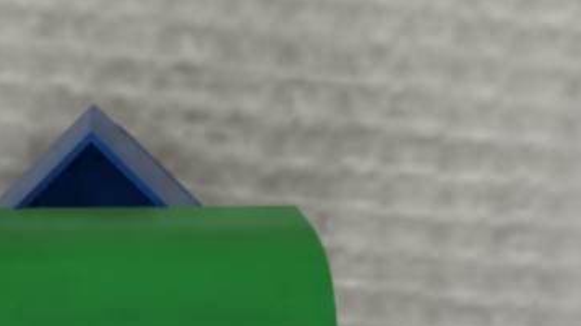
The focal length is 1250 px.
<question>How far away does the surface at [495, 276] sit from the point where this was shot?</question>
<answer>Around 25.8 centimetres</answer>
<question>How far away does the surface at [208, 283] sit from the point where this was shot?</question>
<answer>Around 15.8 centimetres</answer>
<question>How far away does the surface at [276, 226] sit from the point where this was shot?</question>
<answer>Around 17.5 centimetres</answer>
<question>How far away does the surface at [200, 164] sit from the point where this was shot?</question>
<answer>Around 24.6 centimetres</answer>
<question>How far away does the surface at [417, 21] sit from the point where this was shot?</question>
<answer>Around 24.8 centimetres</answer>
